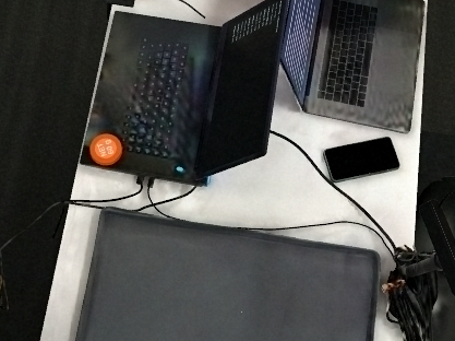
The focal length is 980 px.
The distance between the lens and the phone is 2.2 metres.
